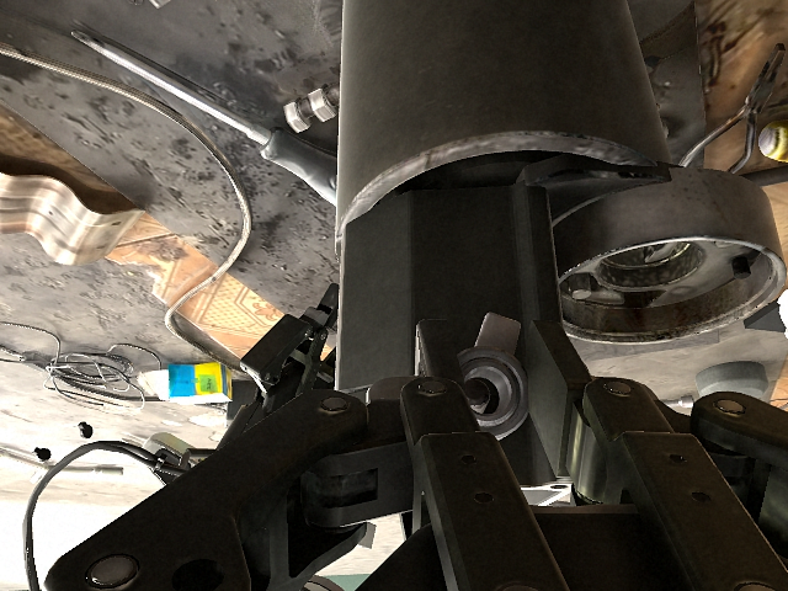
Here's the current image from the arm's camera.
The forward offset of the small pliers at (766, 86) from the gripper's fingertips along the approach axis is 0.267 metres.
